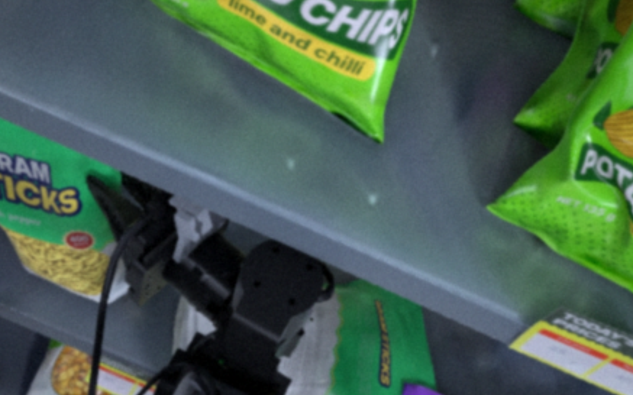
(1) please estimate depth for the point at [362, 25]
Measure in meters.
Solution: 0.517
(2) please estimate depth for the point at [577, 342]
Measure in meters.
Solution: 0.501
(3) please estimate depth for the point at [186, 0]
Measure in meters.
Solution: 0.542
(4) please estimate depth for the point at [375, 353]
Measure in meters.
Solution: 0.840
(5) please estimate depth for the point at [280, 290]
Measure in meters.
Solution: 0.542
